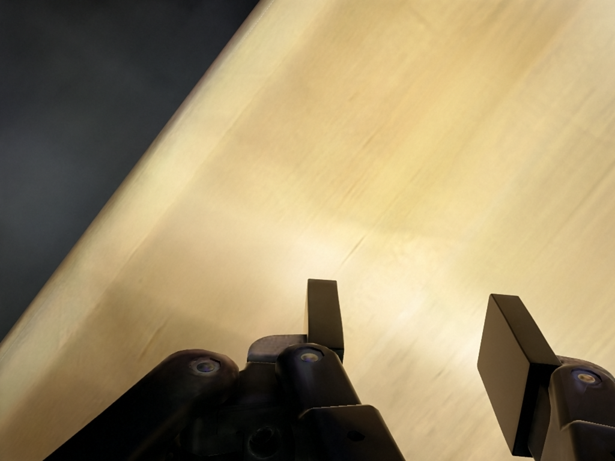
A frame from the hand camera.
Tell me the distance from the viewpoint to the point at (251, 49).
approximately 10.5 inches
What's the depth to the point at (379, 18)?
approximately 10.5 inches
What's the distance to the point at (582, 332) from the camera position?
approximately 11.6 inches
What's the depth to the point at (66, 277)?
approximately 10.9 inches
Of the point at (524, 27) and the point at (371, 424), which one is farther from the camera?
the point at (524, 27)
depth from camera for the point at (167, 193)
approximately 10.8 inches
distance from the point at (251, 49) to the point at (167, 193)?
approximately 2.6 inches
